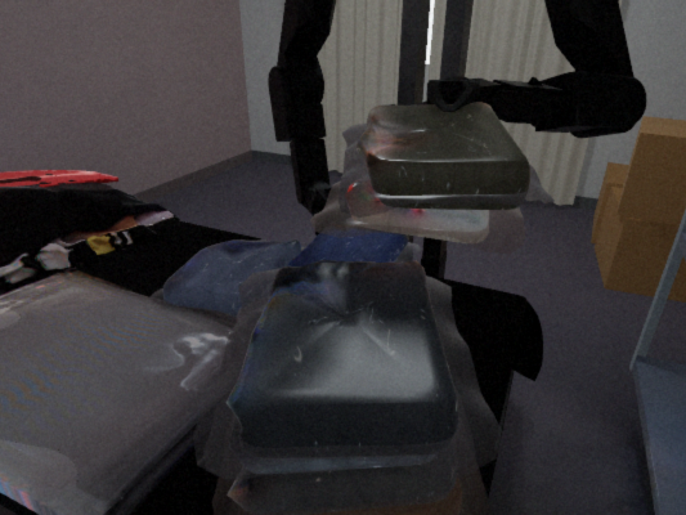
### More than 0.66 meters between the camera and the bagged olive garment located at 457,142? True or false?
false

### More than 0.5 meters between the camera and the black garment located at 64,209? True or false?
true

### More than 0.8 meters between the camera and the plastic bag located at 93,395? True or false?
false

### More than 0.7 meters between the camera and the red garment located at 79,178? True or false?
true

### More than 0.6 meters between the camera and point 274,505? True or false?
false

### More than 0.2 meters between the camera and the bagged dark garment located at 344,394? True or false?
true

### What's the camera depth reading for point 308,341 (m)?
0.349 meters

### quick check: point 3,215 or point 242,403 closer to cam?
point 242,403

